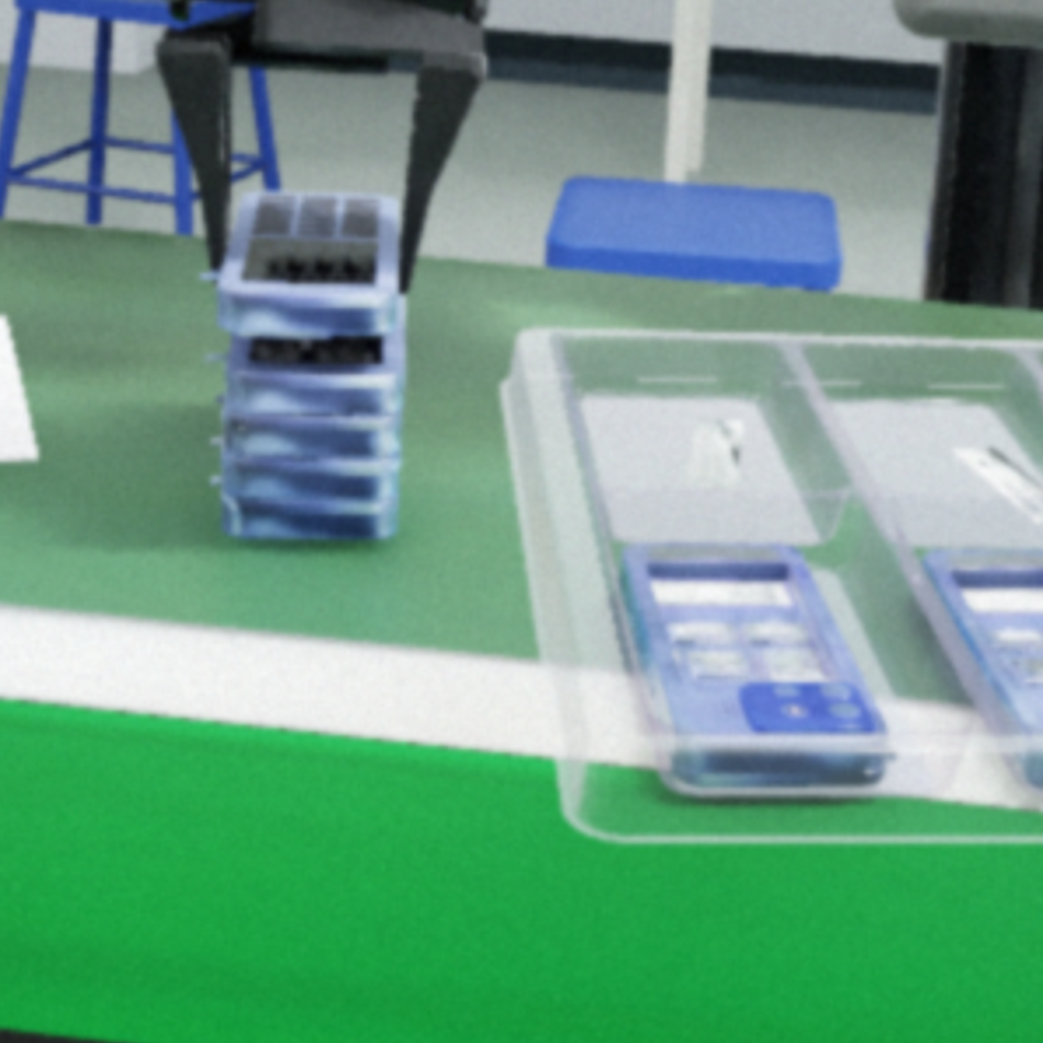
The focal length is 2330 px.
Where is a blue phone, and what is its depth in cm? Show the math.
Pixel: (288, 288)
Edge pixels: (220, 266), (399, 266)
Size in pixels = 399 − 220 = 179 px
Actual size ≈ 5.5 cm
Depth = focal length × actual size / size in pixels = 2330 × 5.5 / 179 = 71.6 cm
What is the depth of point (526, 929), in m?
0.513
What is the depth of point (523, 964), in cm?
50.0
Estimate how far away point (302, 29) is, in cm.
71.8
